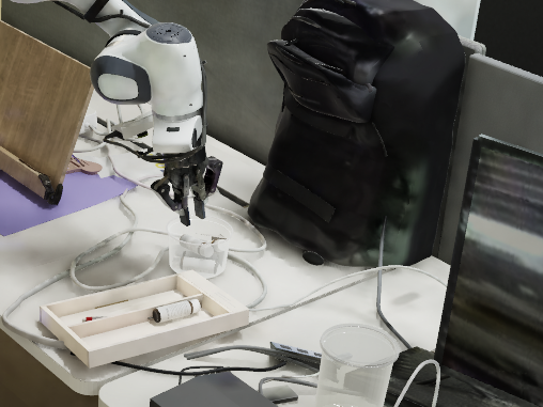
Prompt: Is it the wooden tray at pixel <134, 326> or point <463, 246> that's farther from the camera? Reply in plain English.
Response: My answer is the wooden tray at pixel <134, 326>.

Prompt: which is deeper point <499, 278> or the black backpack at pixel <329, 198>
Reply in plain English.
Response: That's the black backpack at pixel <329, 198>.

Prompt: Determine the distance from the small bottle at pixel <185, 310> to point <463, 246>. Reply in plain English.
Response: Around 0.51 meters.

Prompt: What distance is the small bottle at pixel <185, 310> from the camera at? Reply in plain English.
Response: Around 1.90 meters.

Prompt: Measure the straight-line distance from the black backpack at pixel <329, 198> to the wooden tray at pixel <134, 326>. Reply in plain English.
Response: Just about 0.45 meters.

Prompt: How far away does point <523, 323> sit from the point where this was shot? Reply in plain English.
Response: Its depth is about 1.59 meters.

